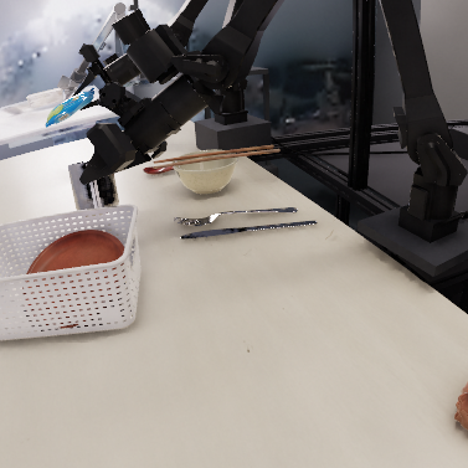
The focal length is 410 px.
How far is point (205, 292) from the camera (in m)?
0.50
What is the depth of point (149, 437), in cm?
31.8
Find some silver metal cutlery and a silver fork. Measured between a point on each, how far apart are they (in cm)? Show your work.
Silver metal cutlery: at (202, 232), depth ≈ 61.7 cm
Silver fork: at (204, 222), depth ≈ 64.8 cm
Difference across the image ≈ 1.8 cm
Depth difference = 64.8 - 61.7 = 3.1 cm
Total distance = sqrt(difference across the image^2 + depth difference^2) = sqrt(1.8^2 + 3.1^2) = 3.6 cm
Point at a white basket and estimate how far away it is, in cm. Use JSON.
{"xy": [118, 315], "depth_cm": 42.5}
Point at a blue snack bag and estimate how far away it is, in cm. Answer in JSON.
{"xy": [62, 114], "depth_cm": 74.4}
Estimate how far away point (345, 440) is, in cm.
31.5
